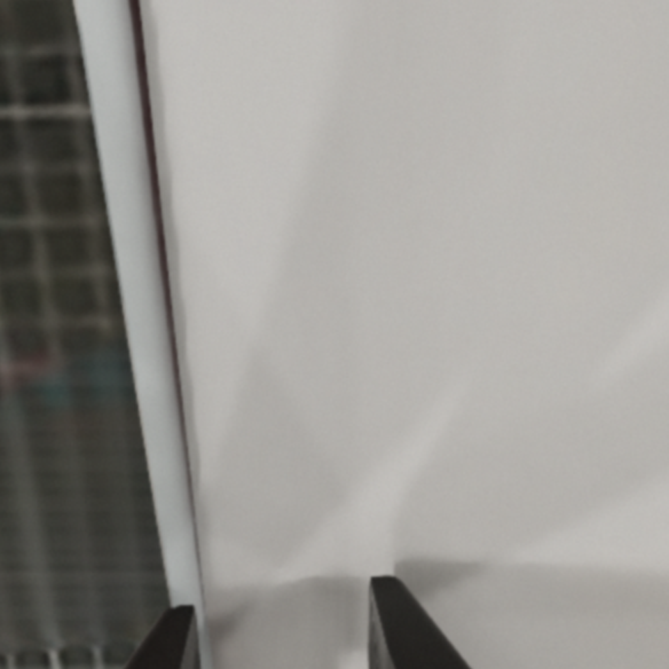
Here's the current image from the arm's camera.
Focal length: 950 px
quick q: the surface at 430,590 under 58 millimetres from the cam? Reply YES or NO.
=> NO
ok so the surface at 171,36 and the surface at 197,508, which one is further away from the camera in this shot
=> The surface at 197,508
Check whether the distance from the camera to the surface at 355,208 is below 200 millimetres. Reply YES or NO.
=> YES
